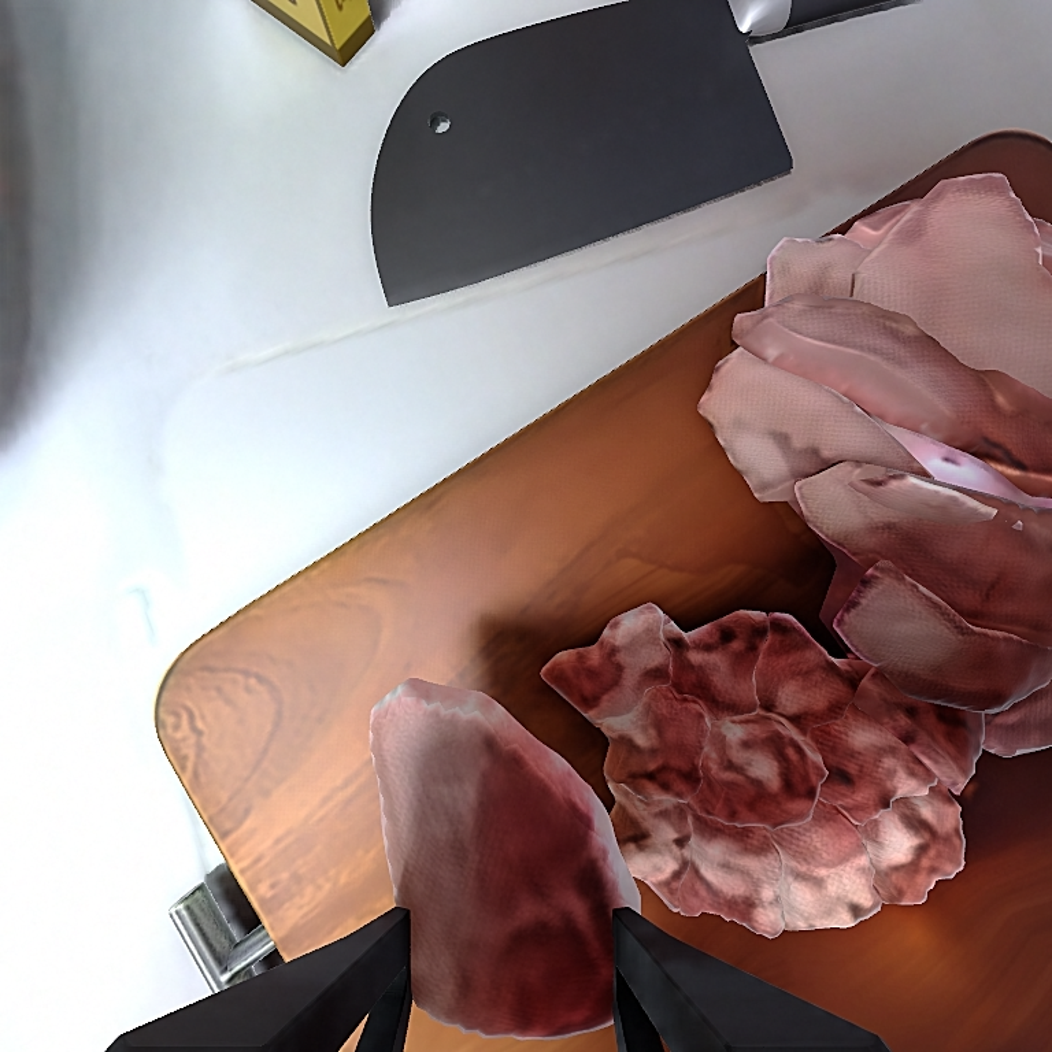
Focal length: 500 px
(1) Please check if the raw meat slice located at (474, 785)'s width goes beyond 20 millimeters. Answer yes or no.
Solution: yes
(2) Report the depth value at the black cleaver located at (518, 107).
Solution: around 210 millimeters
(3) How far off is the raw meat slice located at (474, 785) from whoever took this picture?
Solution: around 110 millimeters
